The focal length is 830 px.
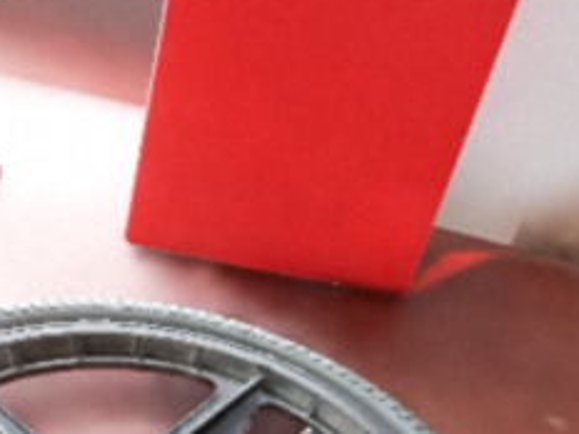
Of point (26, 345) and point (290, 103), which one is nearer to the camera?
point (26, 345)

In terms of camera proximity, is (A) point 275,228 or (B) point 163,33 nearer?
(B) point 163,33

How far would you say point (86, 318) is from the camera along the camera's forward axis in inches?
24.78

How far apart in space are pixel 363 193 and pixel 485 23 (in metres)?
0.192

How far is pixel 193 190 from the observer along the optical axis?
2.678ft

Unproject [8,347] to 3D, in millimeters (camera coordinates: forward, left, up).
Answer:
(580, 203, -94)

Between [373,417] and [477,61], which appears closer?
[373,417]

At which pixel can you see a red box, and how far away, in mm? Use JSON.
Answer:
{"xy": [343, 43], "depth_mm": 759}

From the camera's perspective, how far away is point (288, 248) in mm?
851

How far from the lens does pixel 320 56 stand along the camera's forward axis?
2.503 feet

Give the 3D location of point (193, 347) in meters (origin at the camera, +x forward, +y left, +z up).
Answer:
(0.637, 0.075, -0.102)

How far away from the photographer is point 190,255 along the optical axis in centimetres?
85.1

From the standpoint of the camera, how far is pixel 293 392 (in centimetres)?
62.5

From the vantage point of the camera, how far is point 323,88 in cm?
77.7

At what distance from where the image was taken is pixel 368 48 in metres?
0.763

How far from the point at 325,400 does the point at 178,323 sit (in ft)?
0.433

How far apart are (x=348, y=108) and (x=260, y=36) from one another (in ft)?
0.351

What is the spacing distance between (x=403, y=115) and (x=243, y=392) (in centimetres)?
32.6
